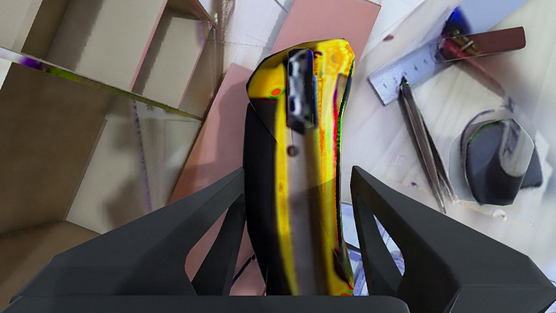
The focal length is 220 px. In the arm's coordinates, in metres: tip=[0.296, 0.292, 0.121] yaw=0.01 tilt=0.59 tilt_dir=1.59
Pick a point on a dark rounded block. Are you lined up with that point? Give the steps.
Dark rounded block: at (495, 169)
Spot straight below the gripper: (302, 170)
Offset right in the image ≈ 0.149 m
Offset up in the image ≈ 0.000 m
Image right, in the arm's axes = (cos(yaw), sin(yaw)) = (cos(0.01), sin(0.01)) = (1.000, 0.010)
Image up, in the arm's axes = (-sin(yaw), cos(yaw)) = (-0.010, 1.000)
Move = offset right × image right + offset up × image up = 0.149 × (1.000, 0.010) + 0.000 × (-0.010, 1.000) = (0.149, 0.001) m
New position = tip + move = (0.296, 0.292) + (0.149, 0.001) = (0.445, 0.293) m
Distance to move = √(0.149² + 0.001²) = 0.149 m
Lined up (within 0.02 m)? 0.149 ≥ 0.02, so no
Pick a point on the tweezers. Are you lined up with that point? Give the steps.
Tweezers: at (431, 161)
Spot straight below the gripper: (302, 170)
Offset right in the image ≈ 0.107 m
Offset up in the image ≈ 0.005 m
Image right, in the arm's axes = (cos(yaw), sin(yaw)) = (cos(0.01), sin(0.01)) = (1.000, 0.010)
Image up, in the arm's axes = (-sin(yaw), cos(yaw)) = (-0.010, 1.000)
Move = offset right × image right + offset up × image up = 0.107 × (1.000, 0.010) + 0.005 × (-0.010, 1.000) = (0.107, 0.006) m
New position = tip + move = (0.296, 0.292) + (0.107, 0.006) = (0.403, 0.298) m
Distance to move = √(0.107² + 0.006²) = 0.107 m
Lined up (within 0.02 m)? 0.107 ≥ 0.02, so no
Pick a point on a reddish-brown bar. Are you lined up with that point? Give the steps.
Reddish-brown bar: at (452, 51)
Spot straight below the gripper: (302, 170)
Offset right in the image ≈ 0.122 m
Offset up in the image ≈ 0.095 m
Image right, in the arm's axes = (cos(yaw), sin(yaw)) = (cos(0.01), sin(0.01)) = (1.000, 0.010)
Image up, in the arm's axes = (-sin(yaw), cos(yaw)) = (-0.010, 1.000)
Move = offset right × image right + offset up × image up = 0.122 × (1.000, 0.010) + 0.095 × (-0.010, 1.000) = (0.121, 0.096) m
New position = tip + move = (0.296, 0.292) + (0.121, 0.096) = (0.417, 0.388) m
Distance to move = √(0.121² + 0.096²) = 0.154 m
Lined up (within 0.02 m)? 0.154 ≥ 0.02, so no
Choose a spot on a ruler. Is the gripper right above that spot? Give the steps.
Ruler: at (414, 57)
Spot straight below the gripper: (302, 170)
Offset right in the image ≈ 0.096 m
Offset up in the image ≈ 0.095 m
Image right, in the arm's axes = (cos(yaw), sin(yaw)) = (cos(0.01), sin(0.01)) = (1.000, 0.010)
Image up, in the arm's axes = (-sin(yaw), cos(yaw)) = (-0.010, 1.000)
Move = offset right × image right + offset up × image up = 0.096 × (1.000, 0.010) + 0.095 × (-0.010, 1.000) = (0.095, 0.096) m
New position = tip + move = (0.296, 0.292) + (0.095, 0.096) = (0.391, 0.388) m
Distance to move = √(0.095² + 0.096²) = 0.135 m
Lined up (within 0.02 m)? 0.135 ≥ 0.02, so no
